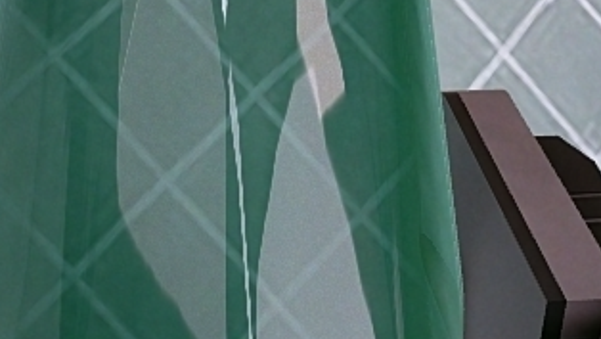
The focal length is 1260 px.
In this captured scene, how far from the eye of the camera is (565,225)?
11.0 cm

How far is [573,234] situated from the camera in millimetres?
109

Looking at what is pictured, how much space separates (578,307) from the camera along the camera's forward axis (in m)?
0.102

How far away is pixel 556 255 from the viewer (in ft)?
0.349

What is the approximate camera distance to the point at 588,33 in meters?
0.423

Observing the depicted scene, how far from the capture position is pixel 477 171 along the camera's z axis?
0.388 ft

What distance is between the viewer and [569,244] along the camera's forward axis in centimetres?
10.8

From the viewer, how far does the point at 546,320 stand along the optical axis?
0.336 ft
